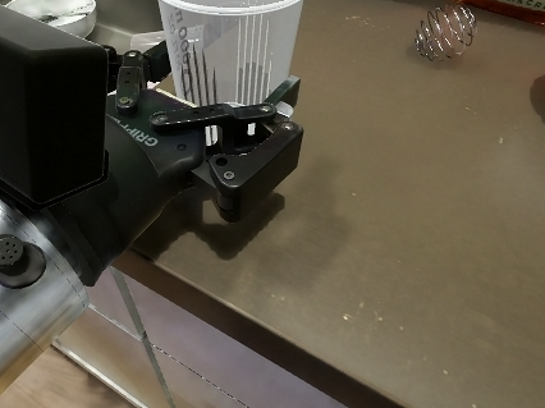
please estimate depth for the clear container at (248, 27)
189 mm
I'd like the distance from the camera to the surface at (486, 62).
394 mm
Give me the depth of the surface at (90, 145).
93 mm
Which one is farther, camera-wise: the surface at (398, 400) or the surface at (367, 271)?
The surface at (367, 271)
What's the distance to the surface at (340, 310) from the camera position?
210 mm
